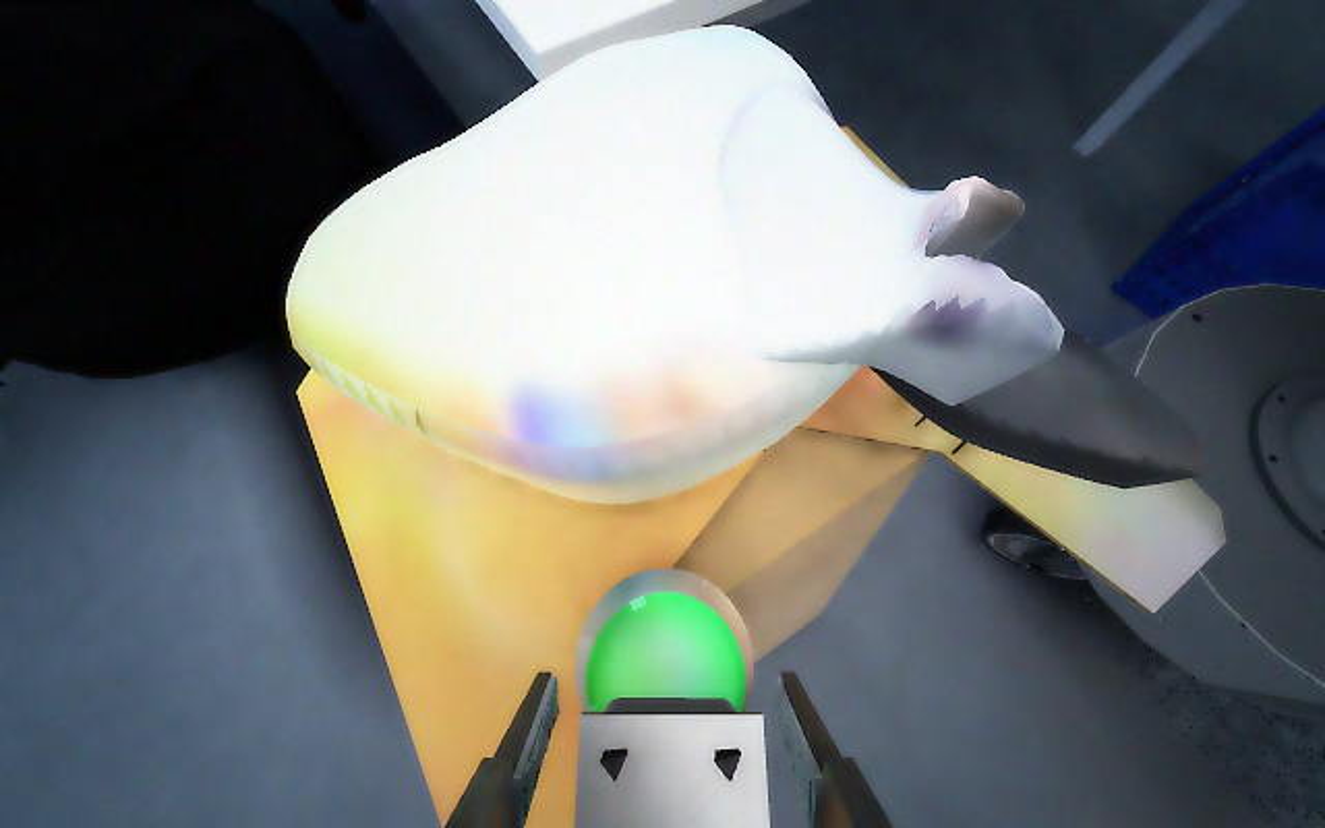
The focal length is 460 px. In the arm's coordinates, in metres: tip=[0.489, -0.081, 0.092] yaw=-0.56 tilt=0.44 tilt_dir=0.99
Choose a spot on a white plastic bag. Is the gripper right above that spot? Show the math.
White plastic bag: pixel (582, 294)
Going straight down, the gripper lands at: (665, 689)
Gap right in the image ~ -0.028 m
Gap up in the image ~ 0.125 m
Image right, in the arm's axes = (cos(yaw), sin(yaw)) = (cos(-0.56), sin(-0.56)) = (0.847, -0.531)
Image up, in the arm's axes = (-sin(yaw), cos(yaw)) = (0.531, 0.847)
Move = gap right * image right + gap up * image up = -0.028 * (0.847, -0.531) + 0.125 * (0.531, 0.847) = (0.043, 0.121) m
New position = tip + move = (0.489, -0.081) + (0.043, 0.121) = (0.532, 0.040) m
Distance to move = sqrt(0.043**2 + 0.121**2) = 0.128 m
Lined up (within 0.02 m)? 0.128 >= 0.02, so no
